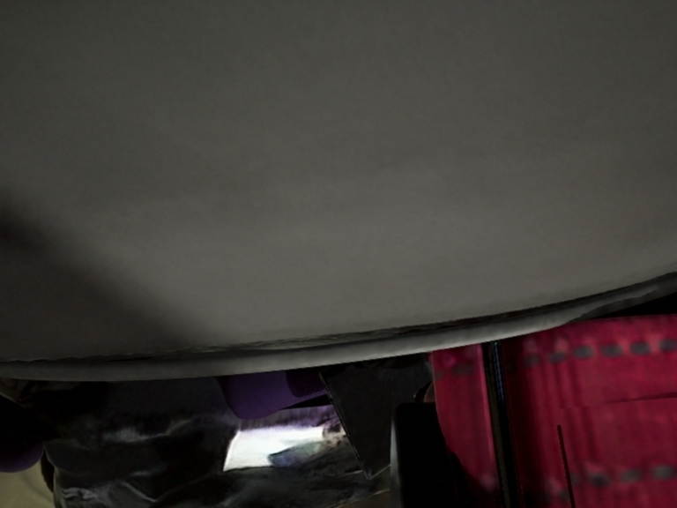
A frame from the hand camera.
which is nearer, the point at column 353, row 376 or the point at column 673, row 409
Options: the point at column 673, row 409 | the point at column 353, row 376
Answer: the point at column 673, row 409
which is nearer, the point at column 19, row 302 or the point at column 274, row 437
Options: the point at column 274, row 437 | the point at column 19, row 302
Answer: the point at column 19, row 302
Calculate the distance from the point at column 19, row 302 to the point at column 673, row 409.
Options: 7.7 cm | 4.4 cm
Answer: 7.7 cm
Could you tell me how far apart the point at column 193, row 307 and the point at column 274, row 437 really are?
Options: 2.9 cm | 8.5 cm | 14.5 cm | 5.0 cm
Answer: 14.5 cm
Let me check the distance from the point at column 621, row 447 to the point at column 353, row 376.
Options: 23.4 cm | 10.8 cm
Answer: 10.8 cm
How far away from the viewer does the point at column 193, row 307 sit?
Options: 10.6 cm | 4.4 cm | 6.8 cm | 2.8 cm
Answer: 6.8 cm
